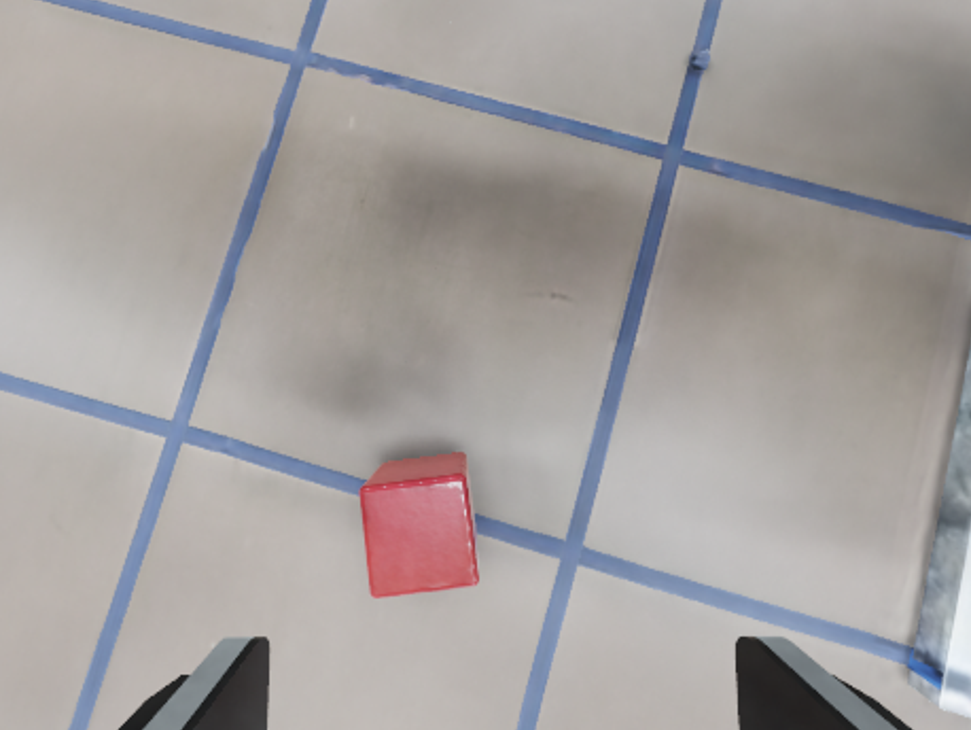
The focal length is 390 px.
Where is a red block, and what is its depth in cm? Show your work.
Position in the image: (401, 495)
Opposite edges: (362, 532), (474, 518)
Size in the image = sqrt((474 - 362)^2 + (532 - 518)^2) = 113 px
Physical size ≈ 5.0 cm
Depth = focal length * physical size / size in the image = 390 * 5.0 / 113 = 17.3 cm
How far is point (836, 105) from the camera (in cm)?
23.4
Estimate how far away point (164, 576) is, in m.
0.221
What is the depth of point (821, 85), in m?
0.235
